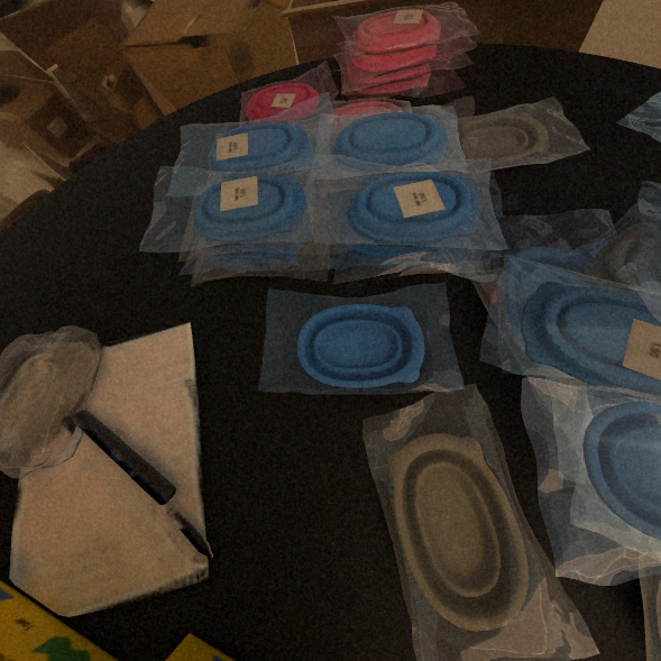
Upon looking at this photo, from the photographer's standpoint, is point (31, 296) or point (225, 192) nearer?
point (225, 192)

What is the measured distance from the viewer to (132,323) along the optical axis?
0.342 meters

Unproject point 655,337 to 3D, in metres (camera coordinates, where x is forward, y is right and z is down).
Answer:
(0.212, 0.265, 0.007)

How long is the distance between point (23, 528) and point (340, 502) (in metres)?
0.328

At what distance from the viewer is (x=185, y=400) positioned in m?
0.292

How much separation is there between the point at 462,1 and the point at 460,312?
697 mm

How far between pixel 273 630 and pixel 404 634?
10.8cm

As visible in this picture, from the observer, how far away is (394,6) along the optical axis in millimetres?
555

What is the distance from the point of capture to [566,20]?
1.816 ft

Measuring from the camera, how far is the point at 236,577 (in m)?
0.227

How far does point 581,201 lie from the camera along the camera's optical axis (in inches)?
13.52

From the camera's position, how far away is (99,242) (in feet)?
1.333

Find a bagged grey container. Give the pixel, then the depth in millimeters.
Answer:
[466, 532], 211 millimeters

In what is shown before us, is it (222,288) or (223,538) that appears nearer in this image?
(223,538)

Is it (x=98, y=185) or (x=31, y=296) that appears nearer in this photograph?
(x=31, y=296)

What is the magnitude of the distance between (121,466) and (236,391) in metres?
0.128

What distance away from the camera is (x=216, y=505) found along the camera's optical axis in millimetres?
251

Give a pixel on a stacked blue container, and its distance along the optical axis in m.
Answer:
[363, 138], 0.324 m

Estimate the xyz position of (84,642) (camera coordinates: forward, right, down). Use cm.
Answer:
(21.6, -21.4, 27.2)

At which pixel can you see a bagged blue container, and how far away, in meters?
(407, 333), 0.282 meters
